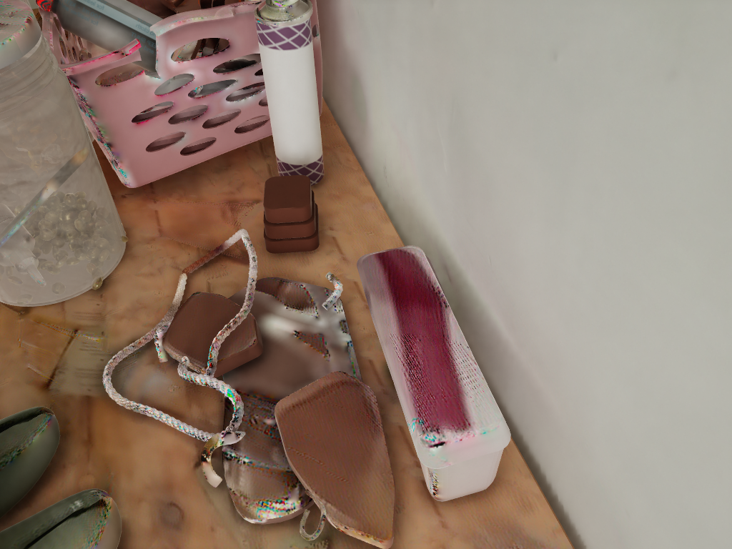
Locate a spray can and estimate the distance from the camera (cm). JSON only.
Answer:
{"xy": [296, 141], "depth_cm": 60.9}

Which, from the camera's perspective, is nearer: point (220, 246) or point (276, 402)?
point (276, 402)

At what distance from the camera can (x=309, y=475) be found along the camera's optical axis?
40.4cm

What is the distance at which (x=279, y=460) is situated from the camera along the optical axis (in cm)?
42.7

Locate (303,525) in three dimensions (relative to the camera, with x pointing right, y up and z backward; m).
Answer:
(-0.037, -0.149, -0.391)

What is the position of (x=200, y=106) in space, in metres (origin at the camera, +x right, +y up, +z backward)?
(-0.157, 0.160, -0.624)

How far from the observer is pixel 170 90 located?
1.997 ft

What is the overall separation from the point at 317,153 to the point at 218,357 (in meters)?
0.247

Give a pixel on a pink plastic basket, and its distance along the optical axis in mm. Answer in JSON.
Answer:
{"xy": [125, 99], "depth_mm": 568}

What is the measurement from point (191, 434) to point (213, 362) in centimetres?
5.2

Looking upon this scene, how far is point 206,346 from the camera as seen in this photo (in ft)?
1.557

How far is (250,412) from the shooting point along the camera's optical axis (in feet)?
1.492

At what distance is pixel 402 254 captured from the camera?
0.482m

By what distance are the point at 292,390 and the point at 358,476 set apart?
3.48 inches

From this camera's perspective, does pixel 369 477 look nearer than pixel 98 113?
Yes

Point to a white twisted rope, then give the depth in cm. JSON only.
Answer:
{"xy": [161, 329], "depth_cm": 49.0}

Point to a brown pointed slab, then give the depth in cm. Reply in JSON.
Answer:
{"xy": [333, 431], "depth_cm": 42.7}

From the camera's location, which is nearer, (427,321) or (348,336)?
(427,321)

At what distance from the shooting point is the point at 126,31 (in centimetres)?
62.2

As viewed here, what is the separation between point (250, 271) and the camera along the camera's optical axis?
49.7 cm

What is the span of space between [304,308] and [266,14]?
242mm
